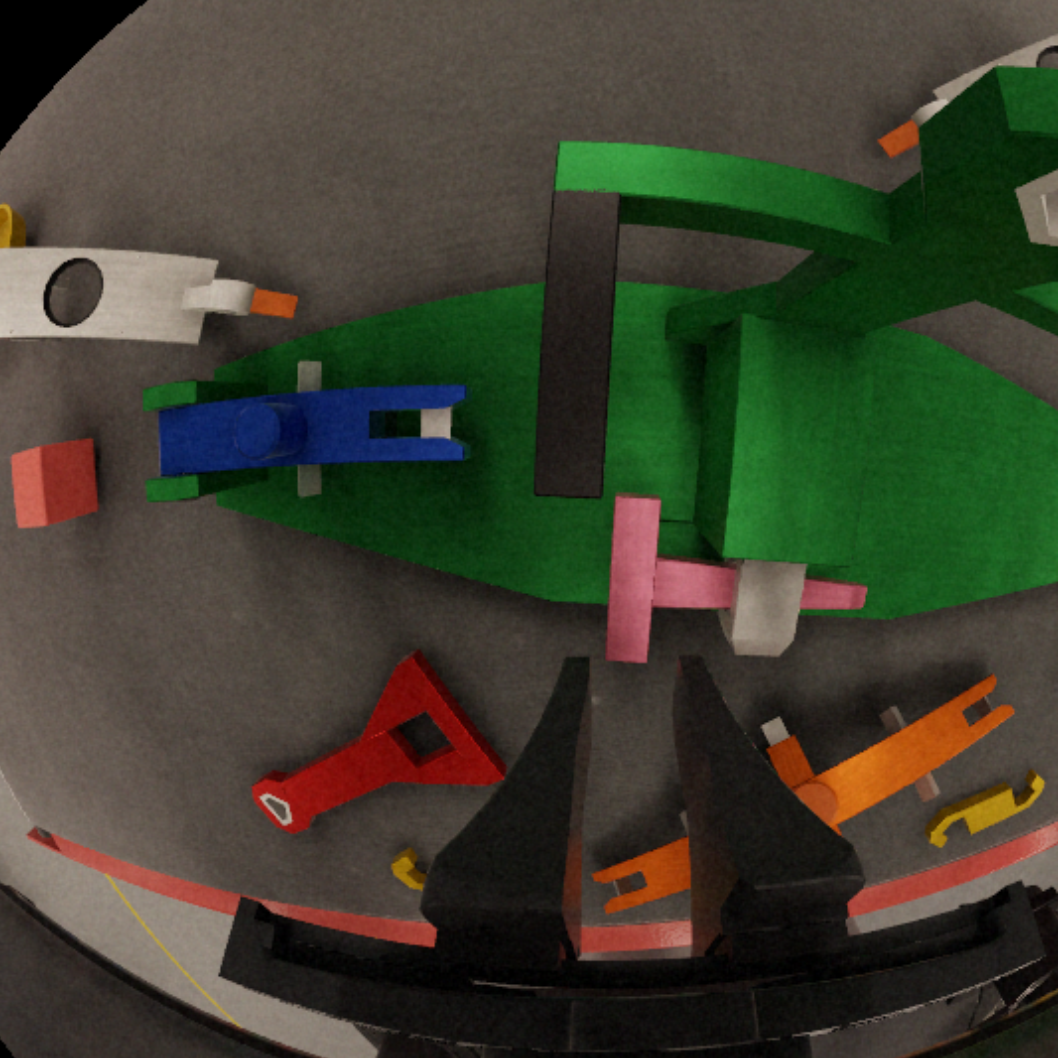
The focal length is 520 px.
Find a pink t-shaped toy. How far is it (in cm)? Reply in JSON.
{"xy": [644, 568], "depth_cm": 13.6}
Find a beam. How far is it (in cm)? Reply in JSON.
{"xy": [933, 729], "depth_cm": 16.6}
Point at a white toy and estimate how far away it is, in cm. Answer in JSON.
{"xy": [163, 310], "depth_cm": 11.6}
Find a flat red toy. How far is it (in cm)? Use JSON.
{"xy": [413, 677], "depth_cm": 17.7}
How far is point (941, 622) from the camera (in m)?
0.18
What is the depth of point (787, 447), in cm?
11.0
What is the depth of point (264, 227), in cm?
13.4
